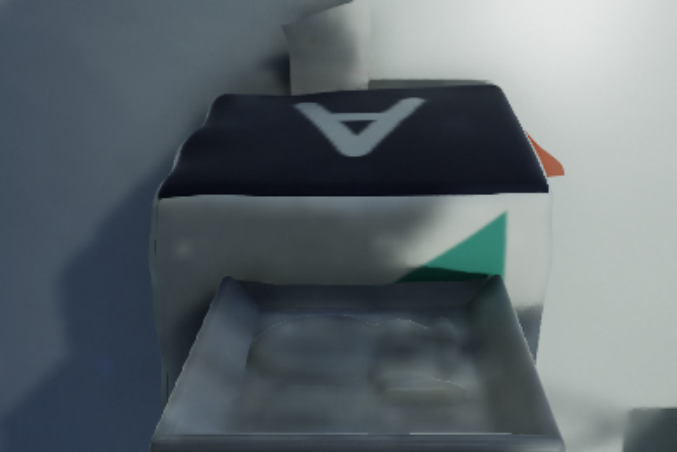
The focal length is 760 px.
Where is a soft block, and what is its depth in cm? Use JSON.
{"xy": [304, 206], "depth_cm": 13.8}
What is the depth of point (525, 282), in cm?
14.7
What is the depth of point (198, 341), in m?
0.120
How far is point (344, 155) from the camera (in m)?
0.154
